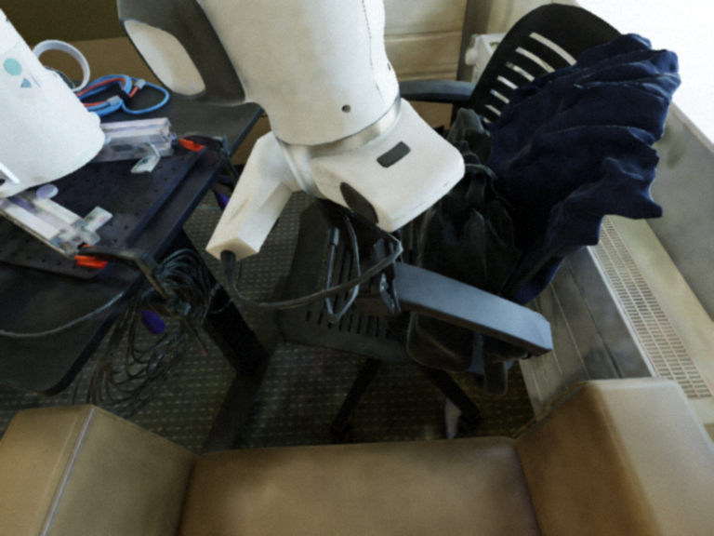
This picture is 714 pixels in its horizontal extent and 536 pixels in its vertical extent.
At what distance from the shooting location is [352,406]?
3.144 feet

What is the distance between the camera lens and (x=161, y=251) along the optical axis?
53.7 centimetres

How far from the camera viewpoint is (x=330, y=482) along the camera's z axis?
24.08 inches

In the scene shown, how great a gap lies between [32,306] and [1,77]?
0.269 meters

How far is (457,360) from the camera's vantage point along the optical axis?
0.590 m

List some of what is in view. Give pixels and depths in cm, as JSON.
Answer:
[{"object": "grey cable", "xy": [114, 300], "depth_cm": 46.7}, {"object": "white ring", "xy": [74, 52], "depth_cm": 75.3}]

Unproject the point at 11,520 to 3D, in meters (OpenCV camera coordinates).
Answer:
(-0.343, 0.250, 0.381)

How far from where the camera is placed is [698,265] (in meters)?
0.564

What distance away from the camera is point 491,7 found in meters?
1.338

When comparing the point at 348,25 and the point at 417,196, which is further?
the point at 417,196

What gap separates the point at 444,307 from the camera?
0.404 meters

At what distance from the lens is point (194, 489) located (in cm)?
63.0

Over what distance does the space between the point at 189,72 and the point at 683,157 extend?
689mm

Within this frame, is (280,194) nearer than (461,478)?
Yes

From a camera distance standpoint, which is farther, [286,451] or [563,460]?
[286,451]

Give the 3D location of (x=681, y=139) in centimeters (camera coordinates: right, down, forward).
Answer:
(49.0, -19.4, 57.8)

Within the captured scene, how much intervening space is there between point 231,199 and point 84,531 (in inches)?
16.28

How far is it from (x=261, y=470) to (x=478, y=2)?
1709 millimetres
